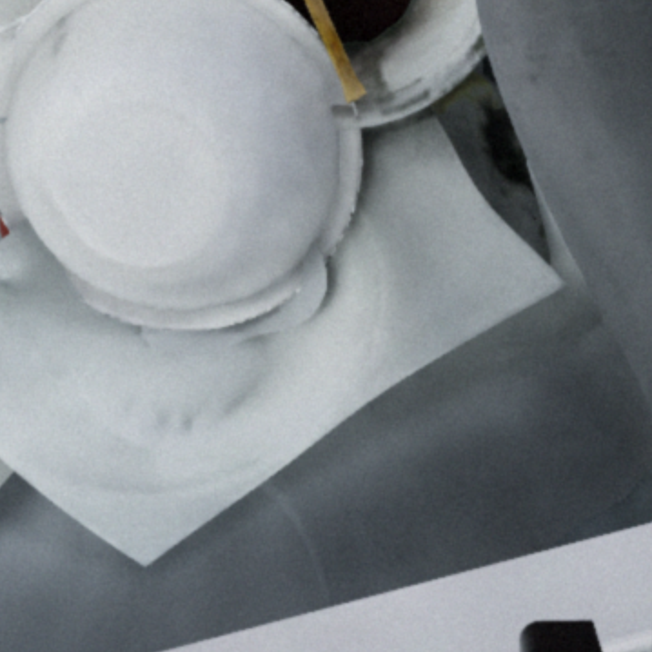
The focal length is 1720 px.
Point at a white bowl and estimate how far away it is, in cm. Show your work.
Position in the image: (195, 102)
Edges: (34, 8), (303, 264)
Apparent size = √((303 − 34)² + (264 − 8)²) = 371 px
Actual size ≈ 14.9 cm
Distance = focal length × actual size ÷ apparent size = 1720 × 14.9 ÷ 371 = 69.1 cm
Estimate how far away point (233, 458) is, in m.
0.684
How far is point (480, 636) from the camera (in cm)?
22.9
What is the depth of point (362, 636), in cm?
24.0
